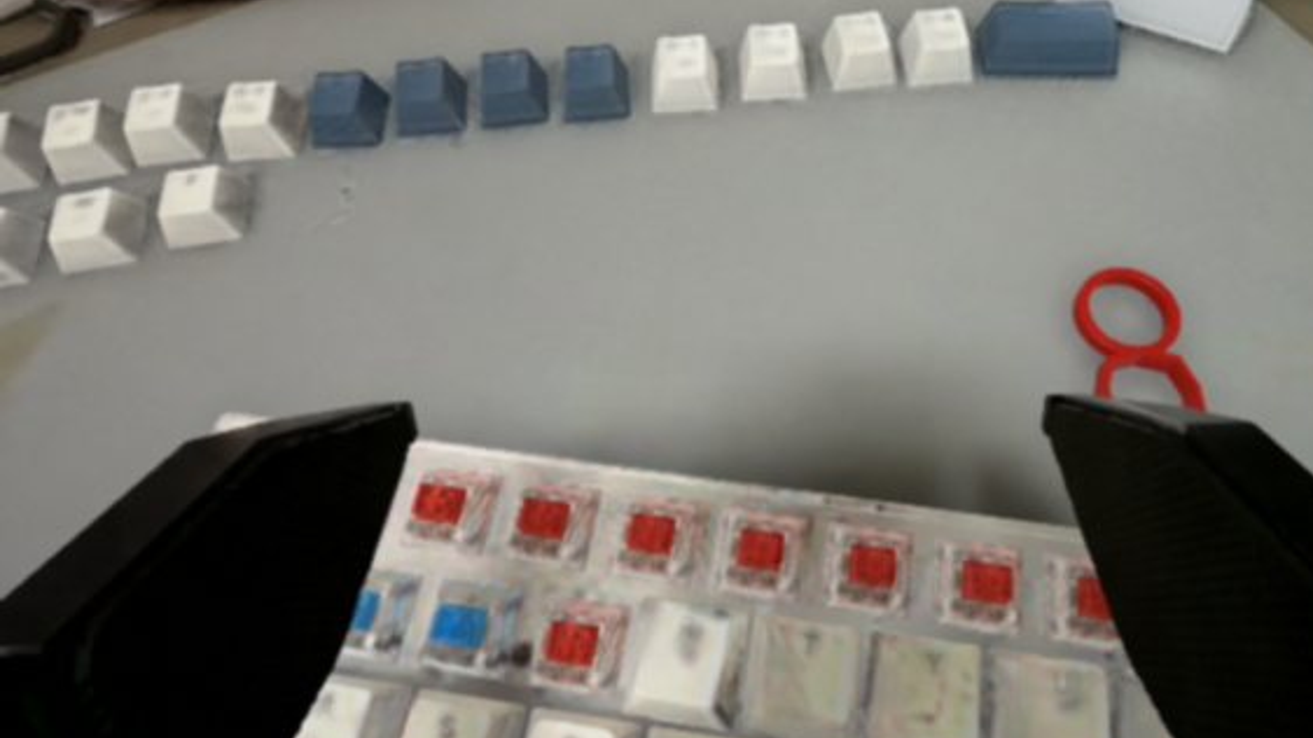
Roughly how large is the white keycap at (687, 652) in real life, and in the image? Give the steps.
Real size: about 1.9 cm
Edge pixels: (677, 723), (695, 602)
Size in the image = sqrt((695 - 677)^2 + (723 - 602)^2) = 122 px
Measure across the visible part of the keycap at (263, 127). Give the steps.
Real size: about 2.0 cm
Edge pixels: (261, 82), (265, 158)
Size in the image = sqrt((265 - 261)^2 + (158 - 82)^2) = 76 px
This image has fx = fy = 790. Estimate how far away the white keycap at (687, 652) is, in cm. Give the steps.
Distance from the camera = focal length * real size / size in the image = 790 * 1.9 / 122 = 12.3 cm
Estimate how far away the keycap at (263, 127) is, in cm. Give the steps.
Distance from the camera = focal length * real size / size in the image = 790 * 2.0 / 76 = 20.8 cm
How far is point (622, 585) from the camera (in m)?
0.140
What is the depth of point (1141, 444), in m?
0.078
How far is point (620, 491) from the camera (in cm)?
14.7
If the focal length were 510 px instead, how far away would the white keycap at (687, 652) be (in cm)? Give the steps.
Distance from the camera = focal length * real size / size in the image = 510 * 1.9 / 122 = 7.9 cm
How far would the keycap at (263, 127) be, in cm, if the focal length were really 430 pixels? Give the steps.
Distance from the camera = focal length * real size / size in the image = 430 * 2.0 / 76 = 11.3 cm
